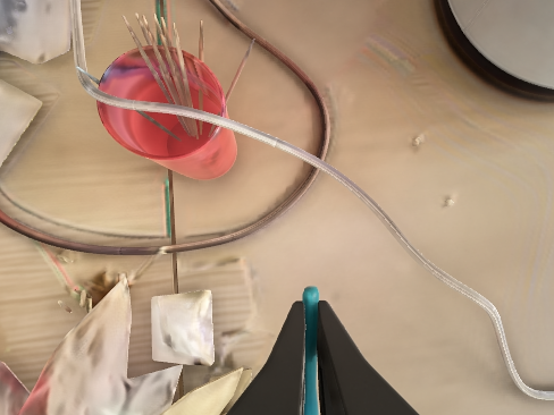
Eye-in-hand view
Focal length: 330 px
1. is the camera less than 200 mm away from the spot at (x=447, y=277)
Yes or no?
yes
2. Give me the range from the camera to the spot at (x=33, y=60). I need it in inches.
8.4 in
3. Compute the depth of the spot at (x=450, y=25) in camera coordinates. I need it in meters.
0.211 m
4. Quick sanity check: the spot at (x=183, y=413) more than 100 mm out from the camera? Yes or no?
yes
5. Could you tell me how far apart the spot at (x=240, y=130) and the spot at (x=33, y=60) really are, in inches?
6.6 in
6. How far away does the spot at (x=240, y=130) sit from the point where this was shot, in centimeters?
14.0 cm
